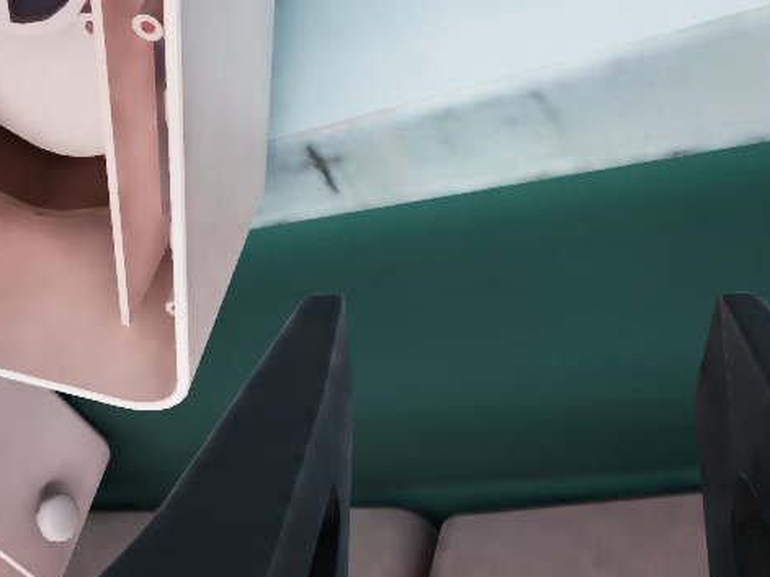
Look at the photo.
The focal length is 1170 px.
Do you need to move left to be aligned with point x=149, y=438? Answer yes or no. yes
Should the jaws be shifted right to match up with point x=234, y=84? Answer yes or no. no
Say how far the tool tip is from point x=604, y=260. Round it. Answer in a sentence. The straight-line distance between the gripper tips and point x=604, y=260 is 21 centimeters.
What's the depth of point x=234, y=84 in this frame? Round it. Answer in a sentence. The depth of point x=234, y=84 is 21 centimeters.
Tool tip moves 40 centimeters along its heading. Still short of point x=149, y=438 afterwards? Answer yes or no. no
